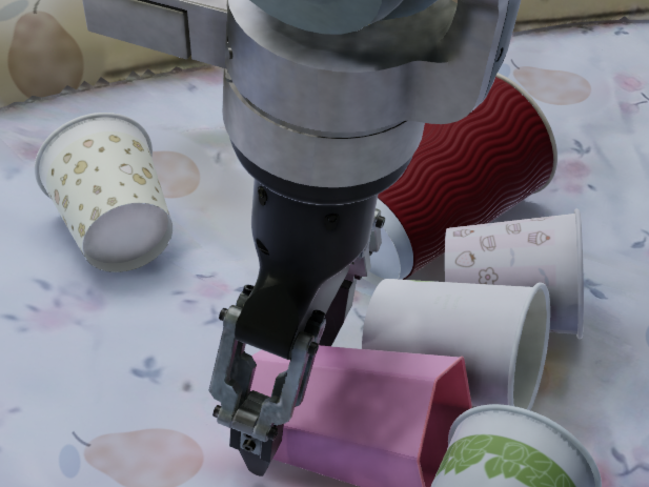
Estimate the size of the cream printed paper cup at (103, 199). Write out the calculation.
Actual size ≈ 9.2 cm
Edges: (81, 115), (122, 271)
Size in pixels = sqrt((122 - 81)^2 + (271 - 115)^2) = 161 px
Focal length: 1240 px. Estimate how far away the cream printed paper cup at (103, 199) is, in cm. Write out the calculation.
Depth = focal length * actual size / size in pixels = 1240 * 9.2 / 161 = 70.9 cm
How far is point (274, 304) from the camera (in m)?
0.49
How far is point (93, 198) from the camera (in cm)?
68.3
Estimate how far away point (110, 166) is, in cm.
69.3
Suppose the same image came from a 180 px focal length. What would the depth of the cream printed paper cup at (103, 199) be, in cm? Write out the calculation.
Depth = focal length * actual size / size in pixels = 180 * 9.2 / 161 = 10.3 cm
